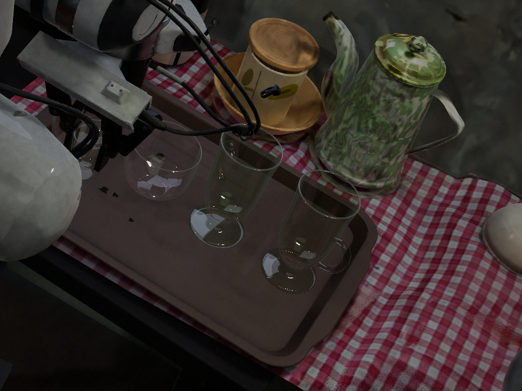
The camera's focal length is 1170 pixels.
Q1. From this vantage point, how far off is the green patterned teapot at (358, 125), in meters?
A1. ~1.48 m

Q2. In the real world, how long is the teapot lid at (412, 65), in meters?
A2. ~0.10 m

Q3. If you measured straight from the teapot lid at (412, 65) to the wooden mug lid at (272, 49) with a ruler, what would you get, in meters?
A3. ~0.19 m

